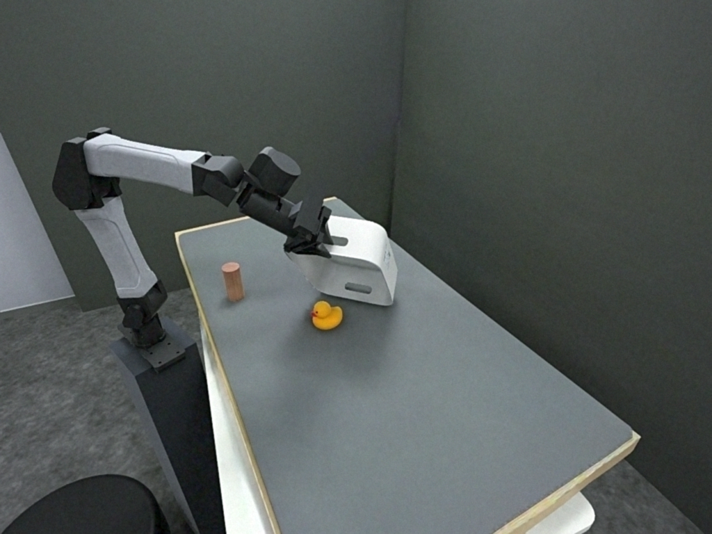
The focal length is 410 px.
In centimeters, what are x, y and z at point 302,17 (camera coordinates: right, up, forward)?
(-25.7, 120.8, 200.5)

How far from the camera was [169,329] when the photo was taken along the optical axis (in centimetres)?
98.7

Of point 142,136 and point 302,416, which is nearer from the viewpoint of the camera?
point 302,416

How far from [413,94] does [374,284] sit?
154.7 cm

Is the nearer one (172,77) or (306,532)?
(306,532)

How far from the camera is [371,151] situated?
2520 millimetres

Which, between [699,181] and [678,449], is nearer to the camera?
[699,181]

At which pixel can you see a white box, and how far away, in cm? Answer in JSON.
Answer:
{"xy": [371, 261], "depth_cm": 80.7}

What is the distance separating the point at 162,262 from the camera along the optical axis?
2.311 meters

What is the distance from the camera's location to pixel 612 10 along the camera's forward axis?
1.210 meters

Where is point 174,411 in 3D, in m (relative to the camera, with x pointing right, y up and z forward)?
(-0.427, -0.339, 0.975)

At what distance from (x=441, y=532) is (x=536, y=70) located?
150.7 centimetres

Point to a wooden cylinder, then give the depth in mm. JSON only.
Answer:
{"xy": [233, 275], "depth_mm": 1033}

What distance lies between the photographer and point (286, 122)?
2.218 metres

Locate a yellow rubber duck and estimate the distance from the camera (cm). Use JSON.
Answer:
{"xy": [322, 309], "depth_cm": 95.1}

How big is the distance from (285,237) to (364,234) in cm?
59.4

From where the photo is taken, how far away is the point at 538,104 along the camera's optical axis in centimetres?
152.0

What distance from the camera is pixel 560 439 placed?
28.87 inches

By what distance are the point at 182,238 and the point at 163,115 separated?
92.8 cm

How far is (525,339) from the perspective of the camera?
187.1 centimetres
